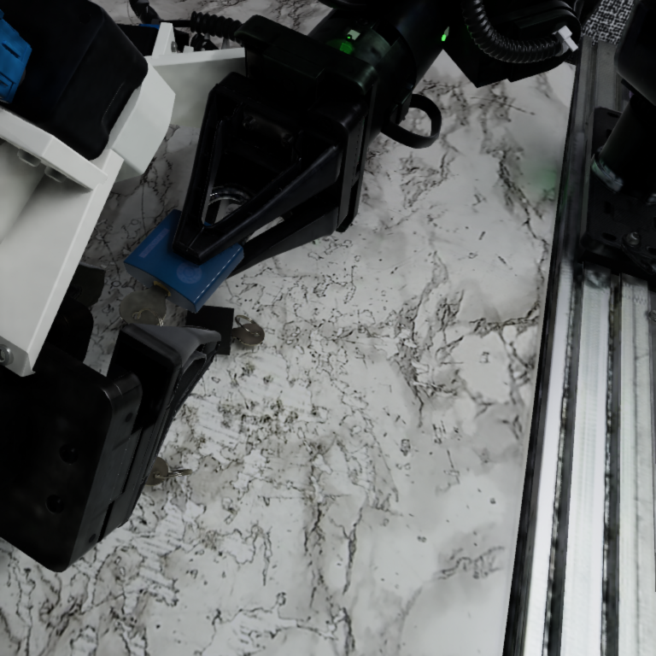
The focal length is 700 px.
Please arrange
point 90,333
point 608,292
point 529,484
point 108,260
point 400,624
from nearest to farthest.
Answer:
point 90,333, point 400,624, point 529,484, point 108,260, point 608,292

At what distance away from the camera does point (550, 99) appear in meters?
0.710

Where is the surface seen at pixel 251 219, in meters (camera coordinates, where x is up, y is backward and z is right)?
(0.046, -0.294, -0.032)

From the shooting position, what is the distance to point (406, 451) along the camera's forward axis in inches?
16.05

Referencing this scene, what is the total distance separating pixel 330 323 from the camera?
462 millimetres

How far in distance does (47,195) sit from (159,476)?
20.7 centimetres

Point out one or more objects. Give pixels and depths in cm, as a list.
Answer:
- silver key (155, 316): 27.7 cm

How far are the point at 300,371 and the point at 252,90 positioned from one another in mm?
180

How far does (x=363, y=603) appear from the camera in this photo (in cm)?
34.6

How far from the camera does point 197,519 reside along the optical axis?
1.179ft

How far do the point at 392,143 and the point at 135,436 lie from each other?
1.523 feet

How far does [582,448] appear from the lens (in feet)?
1.417

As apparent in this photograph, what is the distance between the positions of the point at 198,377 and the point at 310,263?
0.232 m

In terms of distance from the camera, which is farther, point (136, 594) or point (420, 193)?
point (420, 193)

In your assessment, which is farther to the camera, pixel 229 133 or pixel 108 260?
pixel 108 260

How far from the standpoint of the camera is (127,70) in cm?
17.4

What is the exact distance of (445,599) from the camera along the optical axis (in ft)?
1.164

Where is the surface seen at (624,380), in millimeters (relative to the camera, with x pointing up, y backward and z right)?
(-36, -475, 201)
